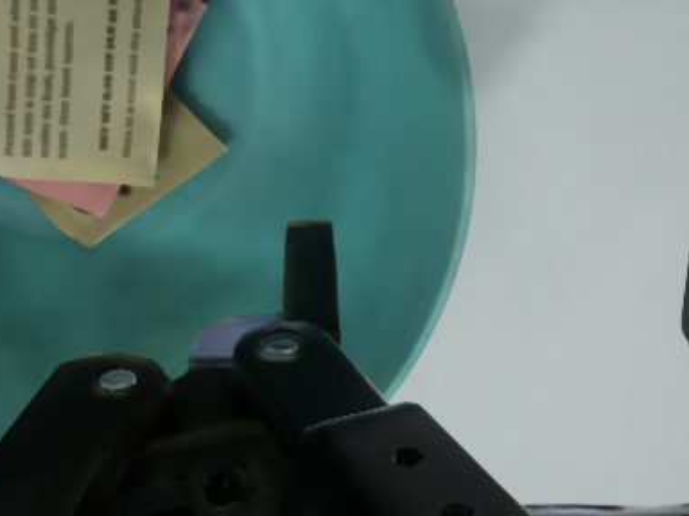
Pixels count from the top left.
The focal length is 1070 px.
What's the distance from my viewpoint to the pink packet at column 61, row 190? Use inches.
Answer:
The pink packet at column 61, row 190 appears at a camera distance of 9.7 in.
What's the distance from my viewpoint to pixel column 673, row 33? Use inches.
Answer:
Pixel column 673, row 33 appears at a camera distance of 10.4 in.
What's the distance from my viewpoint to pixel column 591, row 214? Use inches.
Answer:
Pixel column 591, row 214 appears at a camera distance of 11.2 in.
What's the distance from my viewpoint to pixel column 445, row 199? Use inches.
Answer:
Pixel column 445, row 199 appears at a camera distance of 8.0 in.
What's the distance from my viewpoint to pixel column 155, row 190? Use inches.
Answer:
Pixel column 155, row 190 appears at a camera distance of 10.0 in.
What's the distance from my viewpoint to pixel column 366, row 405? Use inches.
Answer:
Pixel column 366, row 405 appears at a camera distance of 4.3 in.
